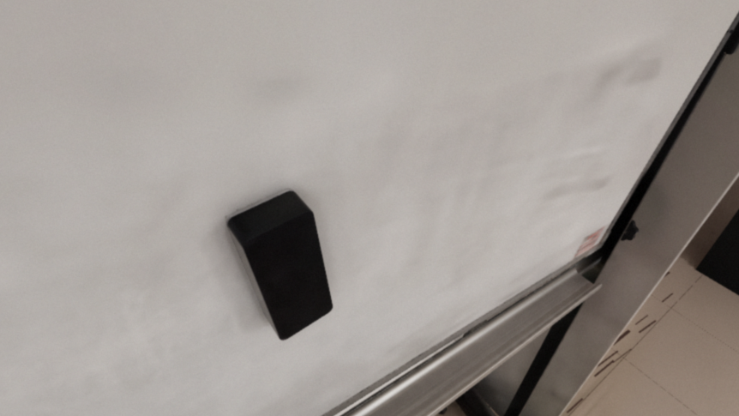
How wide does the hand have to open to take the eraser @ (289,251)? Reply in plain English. About 53 millimetres.
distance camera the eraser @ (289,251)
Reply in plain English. 294 millimetres.
